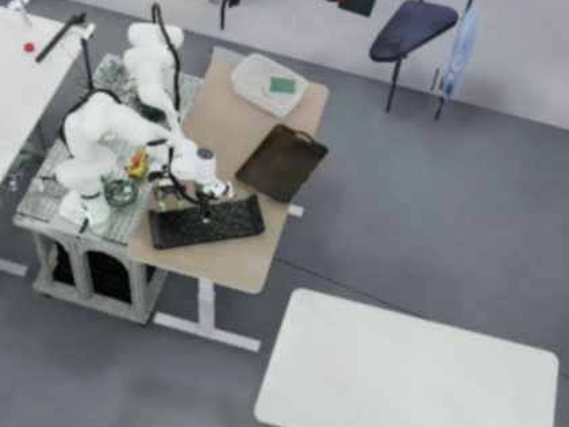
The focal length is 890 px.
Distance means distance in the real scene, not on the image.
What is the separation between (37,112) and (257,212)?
1.21m

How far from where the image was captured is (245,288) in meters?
3.68

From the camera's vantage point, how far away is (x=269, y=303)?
15.273 feet

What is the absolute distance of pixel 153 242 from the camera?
3.71 metres

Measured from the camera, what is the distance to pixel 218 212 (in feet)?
12.63

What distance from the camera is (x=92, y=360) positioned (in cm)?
440.8

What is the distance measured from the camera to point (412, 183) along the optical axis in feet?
16.93

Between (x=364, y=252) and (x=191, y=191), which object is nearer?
(x=191, y=191)

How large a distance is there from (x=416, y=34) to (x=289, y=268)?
58.40 inches

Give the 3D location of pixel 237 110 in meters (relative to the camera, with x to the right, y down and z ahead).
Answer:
(-0.225, -0.492, 4.218)

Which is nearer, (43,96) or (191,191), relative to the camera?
(191,191)

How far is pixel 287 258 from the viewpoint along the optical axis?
4.82m

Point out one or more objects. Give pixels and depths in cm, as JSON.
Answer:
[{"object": "dark tray", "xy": [280, 164], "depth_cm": 405.1}, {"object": "clear plastic box", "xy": [280, 106], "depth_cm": 410.8}, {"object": "black pcb rack", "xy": [156, 230], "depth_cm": 374.9}]

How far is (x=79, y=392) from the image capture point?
4309 mm

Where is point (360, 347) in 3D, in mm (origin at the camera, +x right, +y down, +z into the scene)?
(304, 540, 3567)

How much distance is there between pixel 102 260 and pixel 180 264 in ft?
2.22

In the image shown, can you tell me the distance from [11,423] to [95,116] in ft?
5.57

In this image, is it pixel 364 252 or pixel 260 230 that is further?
pixel 364 252
